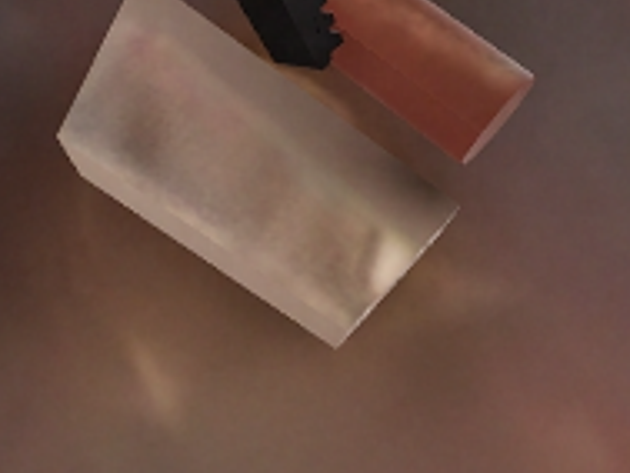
What's the range from the camera to the block @ x=195, y=111?
A) 196 mm
B) 124 mm
B)
I'd like to know the distance between the point at x=311, y=44 and the block @ x=195, y=111.
A) 30 mm
B) 17 mm
C) 55 mm
A)
More than 53 mm between the camera and the point at x=188, y=74?
A) Yes
B) No
A)
